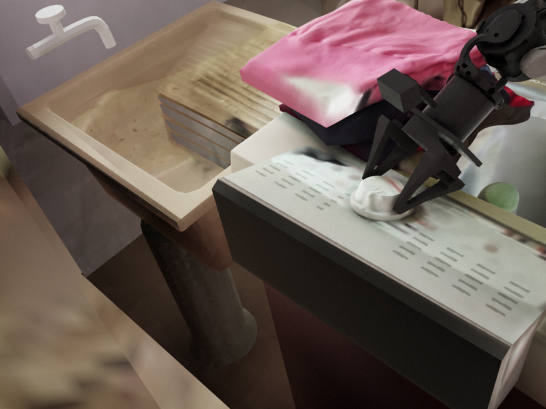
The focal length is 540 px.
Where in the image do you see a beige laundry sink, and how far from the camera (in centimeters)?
(198, 77), 141.7 centimeters

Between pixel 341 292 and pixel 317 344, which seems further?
pixel 317 344

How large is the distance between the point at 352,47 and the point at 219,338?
1036mm

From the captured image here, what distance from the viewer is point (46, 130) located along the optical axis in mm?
1157

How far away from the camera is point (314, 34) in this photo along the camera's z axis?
0.776m

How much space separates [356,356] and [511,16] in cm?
58.4

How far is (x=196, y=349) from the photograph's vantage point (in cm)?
161.8

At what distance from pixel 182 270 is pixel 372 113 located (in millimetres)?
760

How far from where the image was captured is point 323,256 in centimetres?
58.1

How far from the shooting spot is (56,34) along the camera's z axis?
0.920m

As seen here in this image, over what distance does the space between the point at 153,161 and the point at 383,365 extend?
0.866 meters

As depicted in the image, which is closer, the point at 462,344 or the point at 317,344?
the point at 462,344

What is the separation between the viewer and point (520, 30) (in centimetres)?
56.0

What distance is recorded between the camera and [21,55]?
3.942ft

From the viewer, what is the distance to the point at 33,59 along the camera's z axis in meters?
0.909

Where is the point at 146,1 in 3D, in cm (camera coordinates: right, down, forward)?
(-31.9, -51.2, 137.1)

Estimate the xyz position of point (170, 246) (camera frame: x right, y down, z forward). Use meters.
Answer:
(-0.238, 0.099, 1.267)

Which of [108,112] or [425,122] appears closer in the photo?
[425,122]
